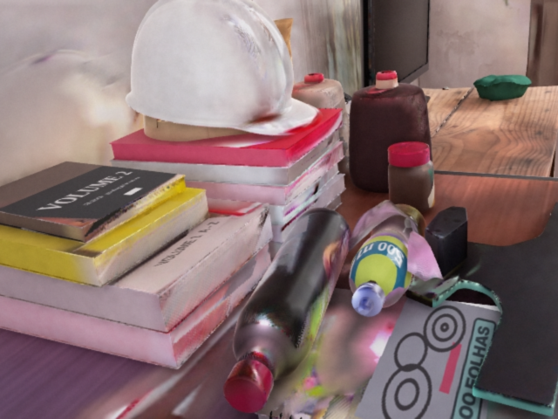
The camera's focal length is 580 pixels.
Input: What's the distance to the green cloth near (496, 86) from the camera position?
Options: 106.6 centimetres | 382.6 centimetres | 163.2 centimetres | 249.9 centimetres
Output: 163.2 centimetres
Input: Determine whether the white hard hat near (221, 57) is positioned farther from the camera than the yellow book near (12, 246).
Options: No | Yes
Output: Yes
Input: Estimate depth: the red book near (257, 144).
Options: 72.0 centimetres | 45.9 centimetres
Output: 72.0 centimetres
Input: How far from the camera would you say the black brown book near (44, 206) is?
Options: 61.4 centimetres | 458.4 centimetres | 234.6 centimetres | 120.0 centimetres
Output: 61.4 centimetres
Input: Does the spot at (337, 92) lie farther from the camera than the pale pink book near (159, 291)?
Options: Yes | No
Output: Yes
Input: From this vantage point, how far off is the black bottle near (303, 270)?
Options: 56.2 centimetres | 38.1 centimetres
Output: 56.2 centimetres
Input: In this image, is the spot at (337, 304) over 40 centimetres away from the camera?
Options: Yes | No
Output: Yes
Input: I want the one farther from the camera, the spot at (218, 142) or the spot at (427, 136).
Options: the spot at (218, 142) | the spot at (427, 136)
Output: the spot at (427, 136)
